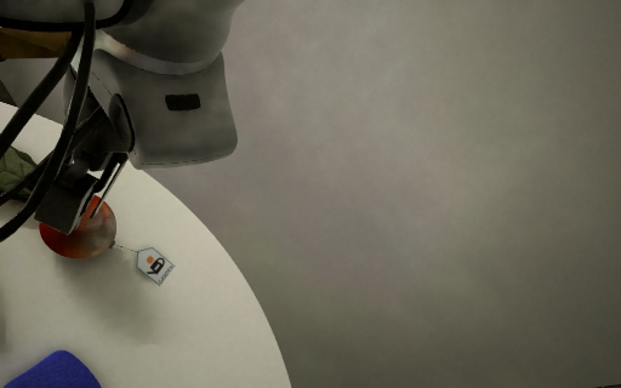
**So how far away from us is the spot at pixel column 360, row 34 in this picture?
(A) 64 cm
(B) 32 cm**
A

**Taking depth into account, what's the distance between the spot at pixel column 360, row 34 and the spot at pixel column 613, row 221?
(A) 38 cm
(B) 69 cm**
A

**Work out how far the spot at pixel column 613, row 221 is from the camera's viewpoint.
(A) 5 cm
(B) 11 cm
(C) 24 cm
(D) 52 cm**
D

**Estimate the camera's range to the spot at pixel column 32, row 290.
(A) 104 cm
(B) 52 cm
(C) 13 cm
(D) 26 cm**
B

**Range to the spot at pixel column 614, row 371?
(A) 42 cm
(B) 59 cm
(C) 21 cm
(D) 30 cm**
B

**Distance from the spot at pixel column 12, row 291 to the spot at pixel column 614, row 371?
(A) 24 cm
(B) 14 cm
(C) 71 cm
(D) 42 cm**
C

